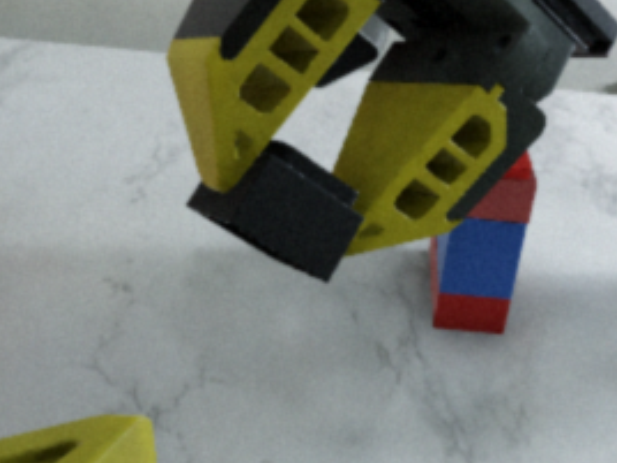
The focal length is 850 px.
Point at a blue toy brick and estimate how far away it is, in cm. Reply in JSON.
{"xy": [475, 261], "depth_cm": 36.0}
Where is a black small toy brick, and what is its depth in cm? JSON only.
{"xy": [298, 231], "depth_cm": 20.9}
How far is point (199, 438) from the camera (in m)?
0.30
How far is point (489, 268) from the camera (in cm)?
36.2
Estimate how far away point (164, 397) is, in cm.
31.7
